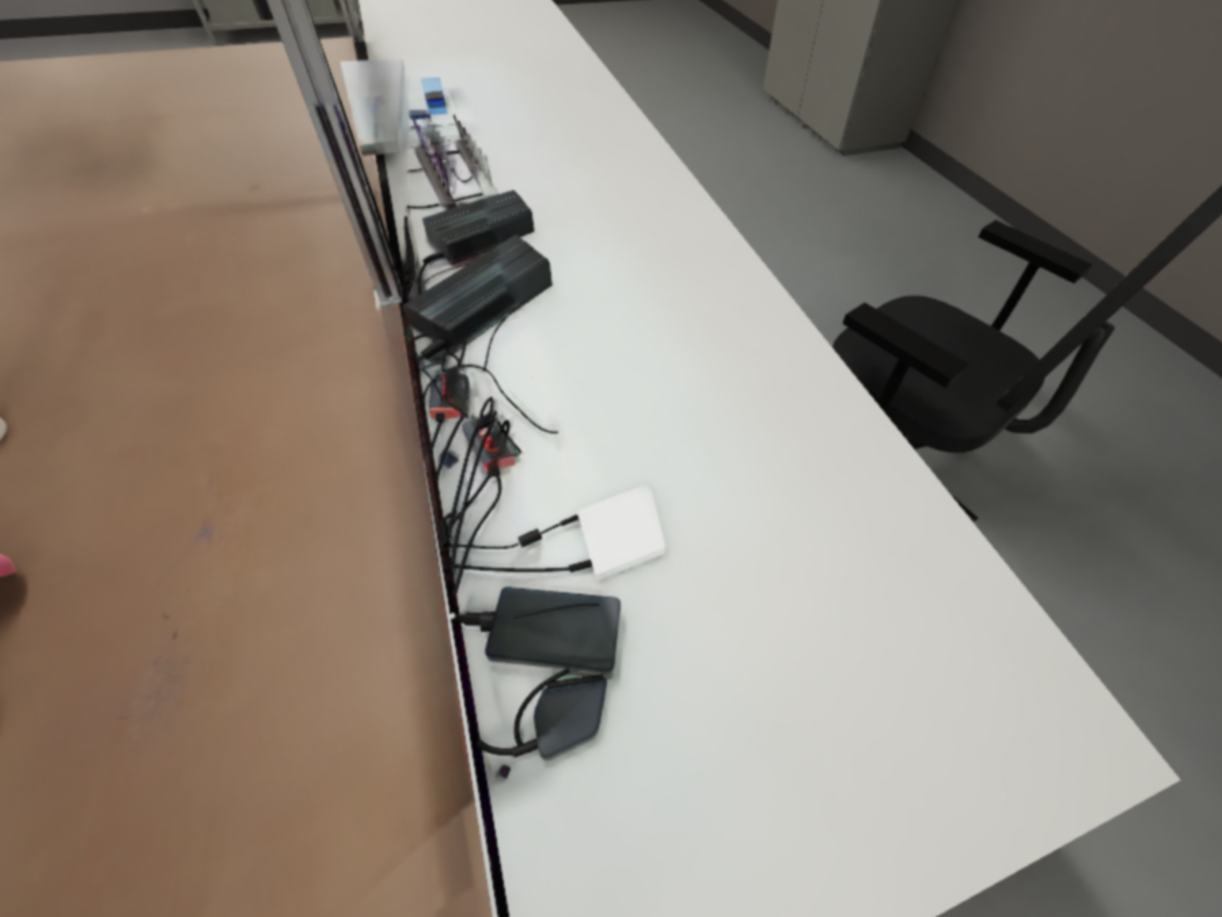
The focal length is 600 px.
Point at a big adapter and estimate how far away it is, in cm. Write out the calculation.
Position in the image: (584, 629)
Endpoints: (491, 626), (617, 638)
Apparent size = sqrt((617 - 491)^2 + (638 - 626)^2) = 127 px
Actual size ≈ 15.7 cm
Distance from the camera = focal length * actual size / apparent size = 600 * 15.7 / 127 = 74.2 cm
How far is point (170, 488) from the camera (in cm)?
87.9
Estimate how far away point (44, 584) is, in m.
0.777
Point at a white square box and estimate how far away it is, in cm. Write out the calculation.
Position in the image: (634, 530)
Endpoints: (585, 546), (658, 518)
Apparent size = sqrt((658 - 585)^2 + (546 - 518)^2) = 78 px
Actual size ≈ 11.4 cm
Distance from the camera = focal length * actual size / apparent size = 600 * 11.4 / 78 = 87.7 cm
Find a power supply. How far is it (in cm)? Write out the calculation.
Position in the image: (456, 234)
Endpoints: (431, 243), (531, 212)
Apparent size = sqrt((531 - 431)^2 + (243 - 212)^2) = 105 px
Actual size ≈ 23.0 cm
Distance from the camera = focal length * actual size / apparent size = 600 * 23.0 / 105 = 131.4 cm
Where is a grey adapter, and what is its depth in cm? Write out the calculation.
Position in the image: (572, 708)
Endpoints: (535, 725), (602, 714)
Apparent size = sqrt((602 - 535)^2 + (725 - 714)^2) = 68 px
Actual size ≈ 7.8 cm
Distance from the camera = focal length * actual size / apparent size = 600 * 7.8 / 68 = 68.8 cm
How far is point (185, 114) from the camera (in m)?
1.655
